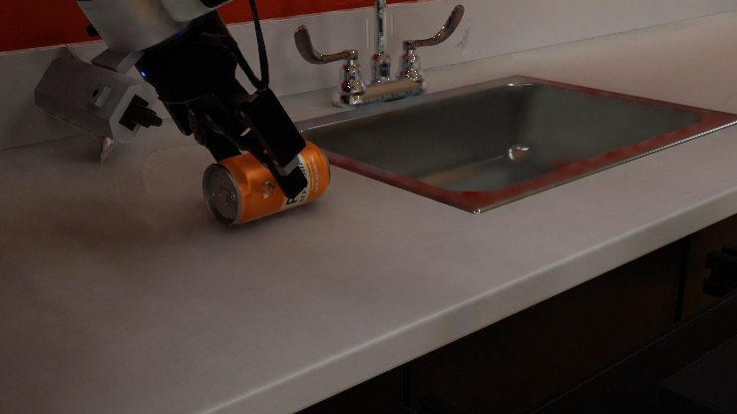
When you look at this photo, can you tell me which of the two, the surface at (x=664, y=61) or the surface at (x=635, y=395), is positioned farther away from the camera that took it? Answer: The surface at (x=664, y=61)
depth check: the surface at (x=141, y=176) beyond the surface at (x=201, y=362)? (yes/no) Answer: Yes
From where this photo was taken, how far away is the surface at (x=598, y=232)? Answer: 70.9 centimetres
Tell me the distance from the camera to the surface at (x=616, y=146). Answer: 116.9 centimetres
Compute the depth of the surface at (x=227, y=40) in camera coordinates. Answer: 59.7 centimetres
